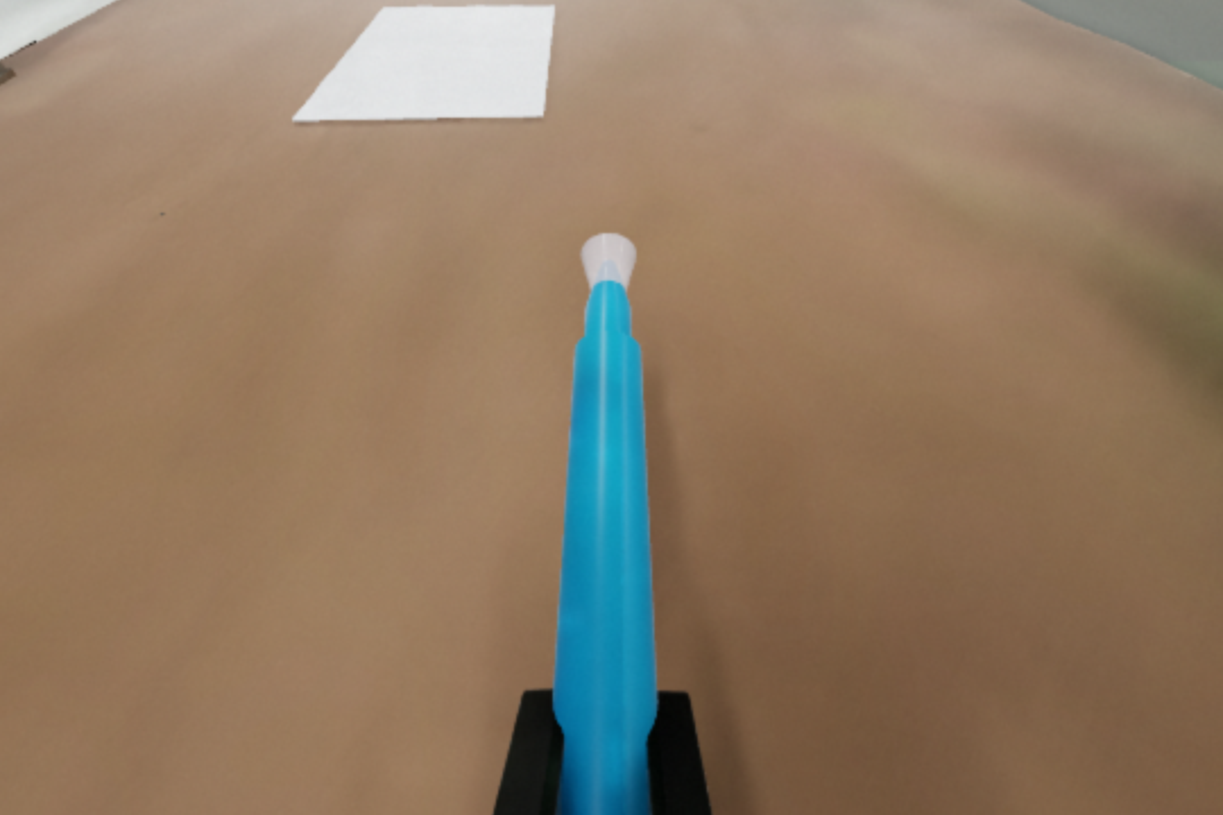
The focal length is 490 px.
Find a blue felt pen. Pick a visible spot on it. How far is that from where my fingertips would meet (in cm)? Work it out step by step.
Where the fingertips would meet: pixel (606, 748), depth ≈ 7.3 cm
Blue felt pen: pixel (608, 510), depth ≈ 7.9 cm
Ahead = object depth − fingertip depth = 7.9 − 7.3 = 0.6 cm
Right of the fingertips ≈ 0.0 cm
Down from the fingertips ≈ -3.4 cm
Distance = √(ahead² + right² + down²) = √(0.6² + 0.0² + (-3.4)²) = 3.5 cm
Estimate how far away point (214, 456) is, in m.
0.211
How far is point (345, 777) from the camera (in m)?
0.145
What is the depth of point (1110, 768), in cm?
14.7
